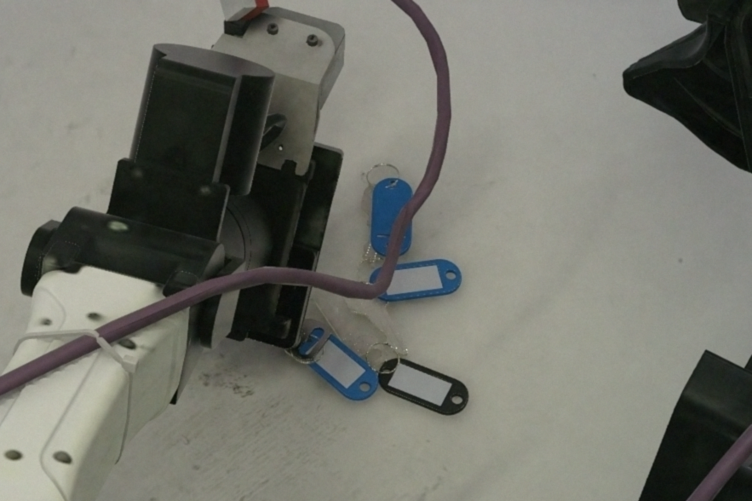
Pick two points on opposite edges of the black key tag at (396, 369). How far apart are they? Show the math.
True size ≈ 8.2 cm
Endpoints: (333, 330), (461, 410)
Apparent size = √((461 - 333)² + (410 - 330)²) = 151 px
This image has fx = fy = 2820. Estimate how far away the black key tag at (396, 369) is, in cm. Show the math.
Distance from the camera = focal length × true size / apparent size = 2820 × 8.2 / 151 = 153.1 cm
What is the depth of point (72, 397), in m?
1.091
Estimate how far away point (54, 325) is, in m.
1.135
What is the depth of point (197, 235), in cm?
124.2
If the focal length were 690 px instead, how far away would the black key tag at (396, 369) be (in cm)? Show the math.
Distance from the camera = focal length × true size / apparent size = 690 × 8.2 / 151 = 37.5 cm
